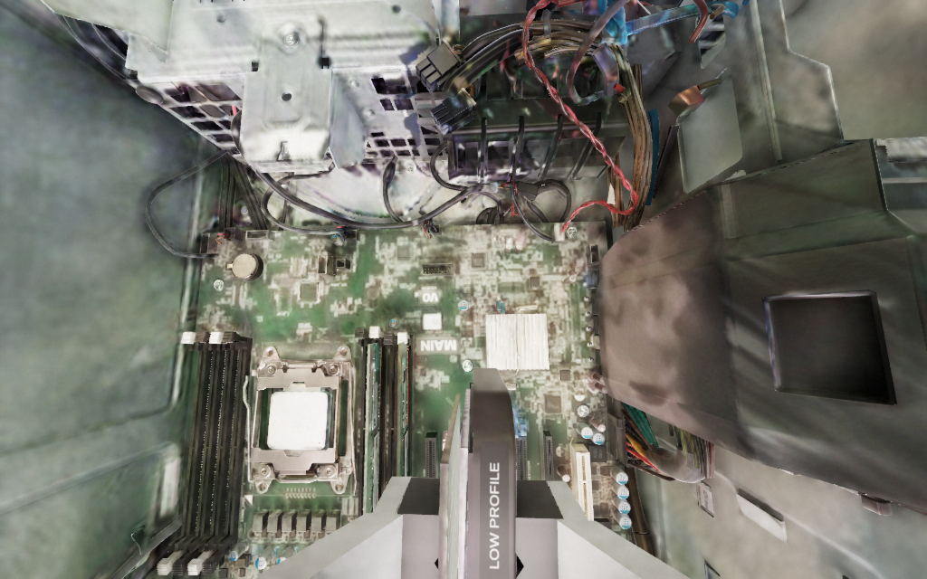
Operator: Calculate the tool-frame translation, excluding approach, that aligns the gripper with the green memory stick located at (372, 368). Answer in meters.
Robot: 0.067 m to the left, 0.017 m up
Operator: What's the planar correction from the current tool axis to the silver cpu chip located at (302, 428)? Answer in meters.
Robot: 0.121 m to the left, 0.027 m down
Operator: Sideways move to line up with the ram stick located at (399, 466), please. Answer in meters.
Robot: 0.046 m to the left
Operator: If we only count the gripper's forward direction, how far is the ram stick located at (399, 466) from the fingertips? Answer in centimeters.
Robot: ~10.4 cm
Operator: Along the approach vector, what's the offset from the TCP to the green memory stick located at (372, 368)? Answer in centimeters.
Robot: ~11.2 cm
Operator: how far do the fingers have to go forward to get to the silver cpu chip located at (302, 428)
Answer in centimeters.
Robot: ~12.9 cm
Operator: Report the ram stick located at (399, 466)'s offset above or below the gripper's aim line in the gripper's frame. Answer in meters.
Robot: 0.040 m down
